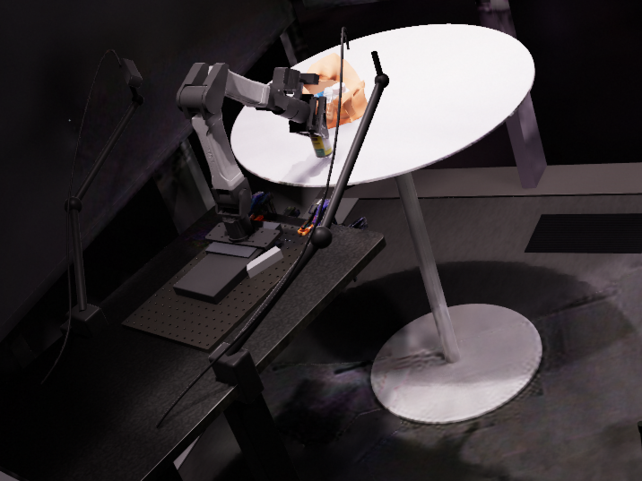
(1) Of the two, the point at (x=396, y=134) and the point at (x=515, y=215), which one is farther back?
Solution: the point at (x=515, y=215)
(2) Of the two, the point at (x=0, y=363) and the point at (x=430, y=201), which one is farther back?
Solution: the point at (x=430, y=201)
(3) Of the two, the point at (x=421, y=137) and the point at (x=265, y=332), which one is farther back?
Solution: the point at (x=421, y=137)
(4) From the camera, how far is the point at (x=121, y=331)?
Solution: around 2.67m
